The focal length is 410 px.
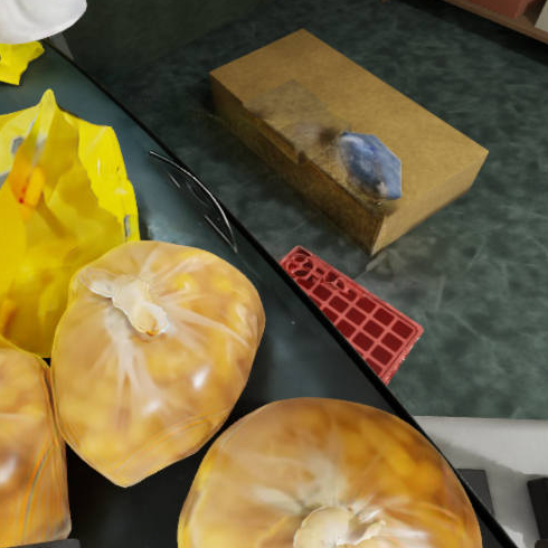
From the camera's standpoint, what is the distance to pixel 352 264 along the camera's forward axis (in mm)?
1621

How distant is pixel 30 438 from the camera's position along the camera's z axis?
216mm

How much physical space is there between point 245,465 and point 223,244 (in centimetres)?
23.4

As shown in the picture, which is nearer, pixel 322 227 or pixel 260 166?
pixel 322 227

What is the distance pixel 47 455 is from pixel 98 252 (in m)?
0.198

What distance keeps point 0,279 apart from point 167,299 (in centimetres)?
24.2

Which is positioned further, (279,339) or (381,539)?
(279,339)

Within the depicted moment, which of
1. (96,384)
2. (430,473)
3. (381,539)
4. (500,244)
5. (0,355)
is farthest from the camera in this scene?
(500,244)

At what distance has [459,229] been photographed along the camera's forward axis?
169.6cm

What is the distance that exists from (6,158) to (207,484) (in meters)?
0.259

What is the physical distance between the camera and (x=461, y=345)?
1426mm

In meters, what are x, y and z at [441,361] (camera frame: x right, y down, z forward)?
(0.562, 0.299, 1.395)

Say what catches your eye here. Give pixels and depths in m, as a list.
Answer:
- tied clear snack bag (130, 383): 0.215 m

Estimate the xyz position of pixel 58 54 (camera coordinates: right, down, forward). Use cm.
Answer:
(-30.5, -30.9, 58.6)

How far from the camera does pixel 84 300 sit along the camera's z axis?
0.245 meters

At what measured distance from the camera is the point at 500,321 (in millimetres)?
1470

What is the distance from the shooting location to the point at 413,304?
1.516 m

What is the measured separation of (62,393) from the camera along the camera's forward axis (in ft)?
0.749
